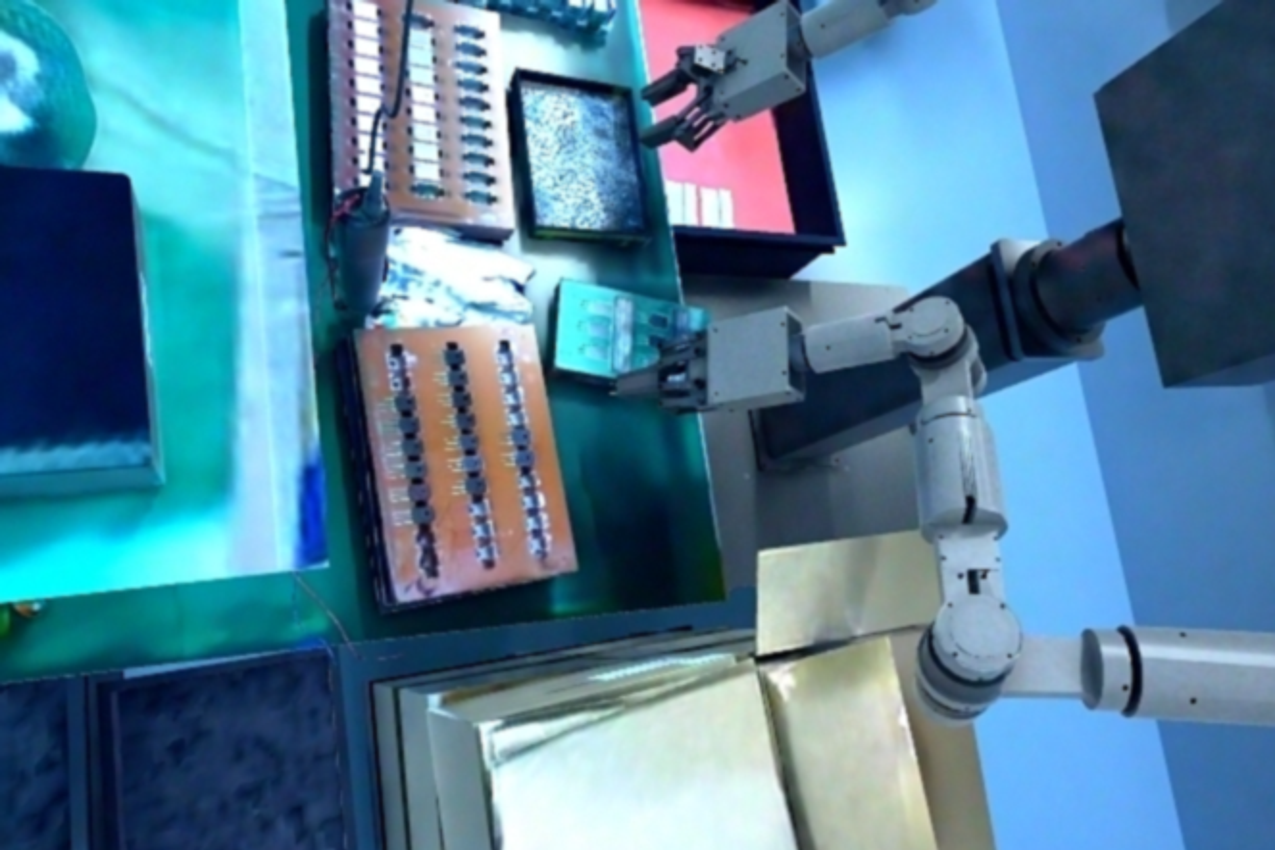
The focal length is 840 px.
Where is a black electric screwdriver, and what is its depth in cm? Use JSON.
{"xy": [360, 237], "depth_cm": 70.0}
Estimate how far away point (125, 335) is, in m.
0.525
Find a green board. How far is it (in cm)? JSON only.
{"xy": [566, 310], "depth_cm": 99.5}
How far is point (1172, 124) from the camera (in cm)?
79.8
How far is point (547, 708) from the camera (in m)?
0.720
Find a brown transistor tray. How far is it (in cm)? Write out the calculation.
Location: (477, 525)
Edges: (442, 327), (486, 588)
Size in pixels = sqrt((486 - 442)^2 + (588 - 327)^2) = 265 px
Actual size ≈ 28.3 cm
Distance from the camera = focal length * actual size / size in pixels = 840 * 28.3 / 265 = 89.7 cm
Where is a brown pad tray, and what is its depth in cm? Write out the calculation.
Location: (470, 37)
Edges: (382, 123), (505, 114)
Size in pixels = sqrt((505 - 382)^2 + (123 - 114)^2) = 123 px
Actual size ≈ 13.9 cm
Distance from the camera = focal length * actual size / size in pixels = 840 * 13.9 / 123 = 94.9 cm
